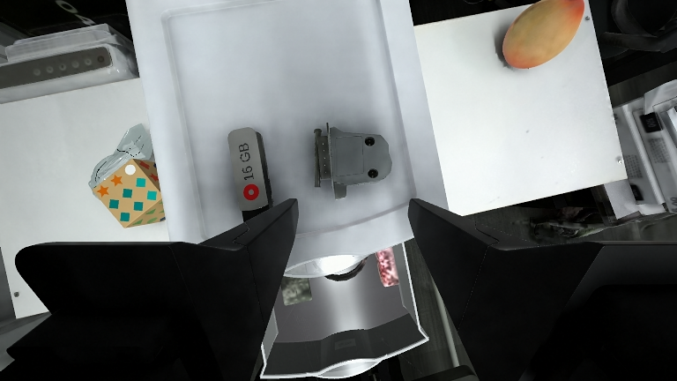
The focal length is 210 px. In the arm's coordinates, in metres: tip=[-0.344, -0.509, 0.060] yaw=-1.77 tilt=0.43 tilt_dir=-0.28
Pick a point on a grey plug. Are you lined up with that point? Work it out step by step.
Grey plug: at (356, 161)
Going straight down, the gripper lands at: (348, 205)
Gap right in the picture: about 0.003 m
Gap up in the picture: about 0.026 m
Picture right, in the arm's axes = (cos(yaw), sin(yaw)) = (cos(-1.77), sin(-1.77)) = (-0.198, -0.980)
Picture up, in the arm's axes = (-sin(yaw), cos(yaw)) = (0.980, -0.198)
Move = gap right * picture right + gap up * picture up = 0.003 * (-0.198, -0.980) + 0.026 * (0.980, -0.198) = (0.025, -0.008) m
Goal = tip + move = (-0.344, -0.509) + (0.025, -0.008) = (-0.319, -0.517) m
Length of the move = sqrt(0.025^2 + (-0.008)^2) = 0.026 m
Lined up (within 0.02 m)? 0.026 >= 0.02, so no
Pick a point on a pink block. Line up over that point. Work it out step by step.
Pink block: at (390, 270)
Going straight down, the gripper lands at: (348, 205)
Gap right in the picture: about 0.051 m
Gap up in the picture: about -0.074 m
Picture right, in the arm's axes = (cos(yaw), sin(yaw)) = (cos(-1.77), sin(-1.77)) = (-0.198, -0.980)
Picture up, in the arm's axes = (-sin(yaw), cos(yaw)) = (0.980, -0.198)
Move = gap right * picture right + gap up * picture up = 0.051 * (-0.198, -0.980) + (-0.074) * (0.980, -0.198) = (-0.083, -0.035) m
Goal = tip + move = (-0.344, -0.509) + (-0.083, -0.035) = (-0.427, -0.544) m
Length of the move = sqrt((-0.083)^2 + (-0.035)^2) = 0.090 m
Lined up before moving (within 0.02 m)? 0.090 >= 0.02, so no
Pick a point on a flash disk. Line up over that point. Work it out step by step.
Flash disk: at (255, 169)
Going straight down, the gripper lands at: (348, 205)
Gap right in the picture: about -0.057 m
Gap up in the picture: about 0.022 m
Picture right, in the arm's axes = (cos(yaw), sin(yaw)) = (cos(-1.77), sin(-1.77)) = (-0.198, -0.980)
Picture up, in the arm's axes = (-sin(yaw), cos(yaw)) = (0.980, -0.198)
Move = gap right * picture right + gap up * picture up = -0.057 * (-0.198, -0.980) + 0.022 * (0.980, -0.198) = (0.033, 0.052) m
Goal = tip + move = (-0.344, -0.509) + (0.033, 0.052) = (-0.311, -0.457) m
Length of the move = sqrt(0.033^2 + 0.052^2) = 0.062 m
Lined up before moving (within 0.02 m)? 0.062 >= 0.02, so no
